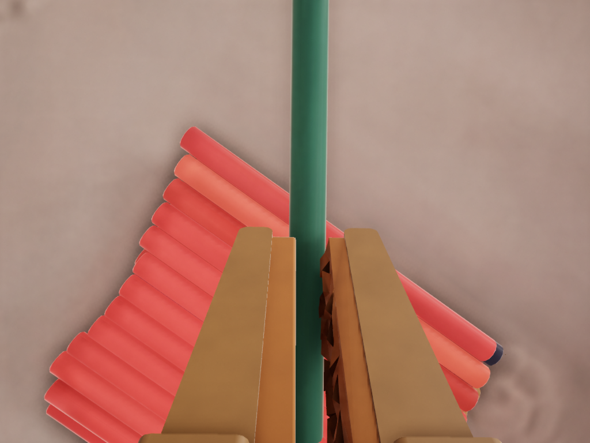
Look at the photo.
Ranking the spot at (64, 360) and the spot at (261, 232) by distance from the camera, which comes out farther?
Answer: the spot at (64, 360)
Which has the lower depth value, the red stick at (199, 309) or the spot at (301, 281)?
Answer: the spot at (301, 281)
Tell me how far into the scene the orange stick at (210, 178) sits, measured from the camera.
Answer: 9.9 centimeters
